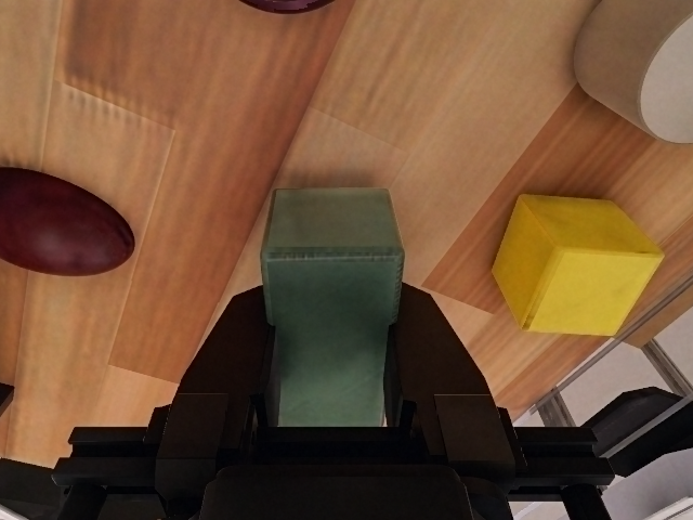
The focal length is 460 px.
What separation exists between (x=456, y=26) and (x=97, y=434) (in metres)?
0.118

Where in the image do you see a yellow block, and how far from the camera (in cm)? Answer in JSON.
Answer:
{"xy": [575, 274], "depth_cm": 12.1}

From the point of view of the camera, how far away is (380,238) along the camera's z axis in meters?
0.097

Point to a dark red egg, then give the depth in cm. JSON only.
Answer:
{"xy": [35, 205], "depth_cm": 12.3}

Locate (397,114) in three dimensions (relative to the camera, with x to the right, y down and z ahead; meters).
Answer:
(0.014, -0.039, 0.124)

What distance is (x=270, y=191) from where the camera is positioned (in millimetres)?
135

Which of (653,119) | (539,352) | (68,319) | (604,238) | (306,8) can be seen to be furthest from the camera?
(539,352)

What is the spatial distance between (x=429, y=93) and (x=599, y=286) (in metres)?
0.067

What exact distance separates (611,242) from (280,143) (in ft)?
0.296

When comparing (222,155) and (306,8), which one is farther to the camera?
(222,155)

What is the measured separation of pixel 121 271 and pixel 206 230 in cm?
3.4

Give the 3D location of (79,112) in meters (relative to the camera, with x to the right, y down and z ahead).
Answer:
(-0.070, -0.039, 0.119)

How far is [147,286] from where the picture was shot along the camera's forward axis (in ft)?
0.507

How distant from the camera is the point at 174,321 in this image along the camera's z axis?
164 millimetres

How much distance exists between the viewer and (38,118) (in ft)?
0.392

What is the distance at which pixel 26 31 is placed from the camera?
0.107 metres

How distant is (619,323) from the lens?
0.435 feet

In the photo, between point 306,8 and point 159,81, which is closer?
point 306,8

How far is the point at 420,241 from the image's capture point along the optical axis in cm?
14.8
